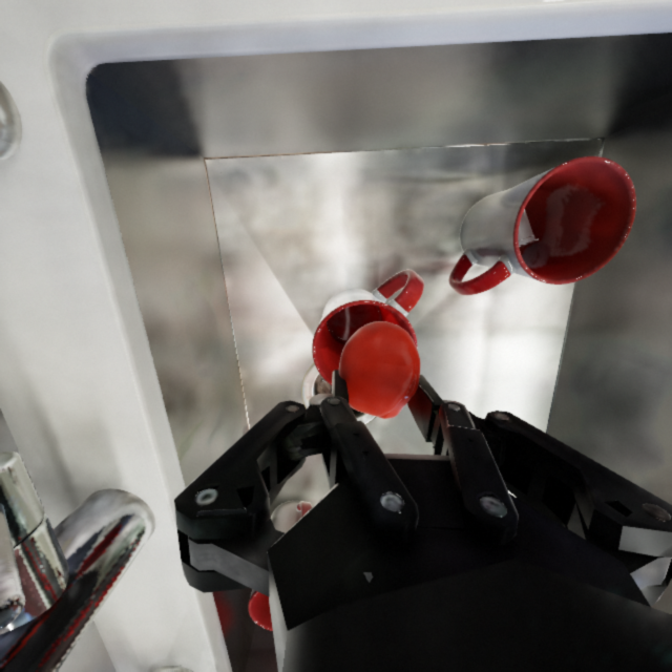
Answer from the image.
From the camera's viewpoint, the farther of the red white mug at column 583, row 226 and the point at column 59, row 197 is the red white mug at column 583, row 226.
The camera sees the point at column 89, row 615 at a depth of 14.7 centimetres.
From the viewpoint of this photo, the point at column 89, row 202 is 14.5 centimetres away.
